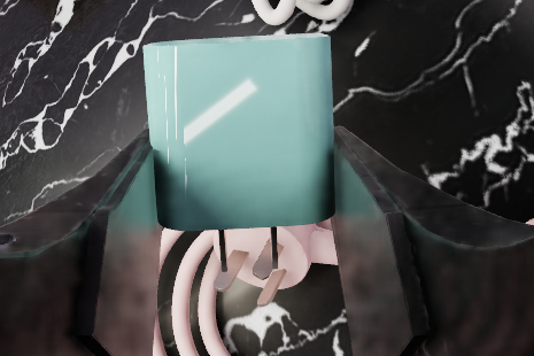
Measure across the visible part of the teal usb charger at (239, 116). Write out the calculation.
Actual span ≈ 4.2 cm
Edges: (236, 36), (245, 228)
Span in pixels = √((245 − 236)² + (228 − 36)²) = 192 px
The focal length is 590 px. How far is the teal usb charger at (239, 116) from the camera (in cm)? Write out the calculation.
Depth = focal length × actual span / span in pixels = 590 × 4.2 / 192 = 12.9 cm
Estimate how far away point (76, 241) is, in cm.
7.9
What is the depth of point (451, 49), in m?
0.237
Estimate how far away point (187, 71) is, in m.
0.125
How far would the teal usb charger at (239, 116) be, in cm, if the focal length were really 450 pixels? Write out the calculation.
Depth = focal length × actual span / span in pixels = 450 × 4.2 / 192 = 9.8 cm
